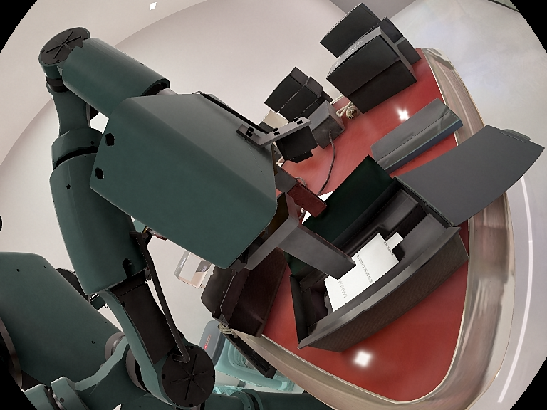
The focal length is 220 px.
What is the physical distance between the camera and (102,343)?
0.230 metres

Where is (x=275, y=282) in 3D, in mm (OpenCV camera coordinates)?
(3, 152, 403)

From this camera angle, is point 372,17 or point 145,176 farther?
point 372,17

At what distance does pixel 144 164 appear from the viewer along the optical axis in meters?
0.067

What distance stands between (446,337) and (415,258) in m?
0.088

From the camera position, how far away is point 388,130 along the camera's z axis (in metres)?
0.383

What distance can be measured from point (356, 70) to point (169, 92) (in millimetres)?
461

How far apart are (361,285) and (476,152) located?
0.676ft

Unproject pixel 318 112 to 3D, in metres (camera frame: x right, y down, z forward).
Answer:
(0.144, -0.296, 0.635)

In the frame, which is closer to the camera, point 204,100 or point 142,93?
point 142,93

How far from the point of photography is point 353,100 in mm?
496

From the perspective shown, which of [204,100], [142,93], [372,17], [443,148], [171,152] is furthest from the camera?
[372,17]

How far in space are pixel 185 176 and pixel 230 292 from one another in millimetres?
312

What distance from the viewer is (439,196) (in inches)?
6.19

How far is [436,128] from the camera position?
0.824ft

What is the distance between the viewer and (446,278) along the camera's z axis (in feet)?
0.514

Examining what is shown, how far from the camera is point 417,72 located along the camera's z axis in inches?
14.99
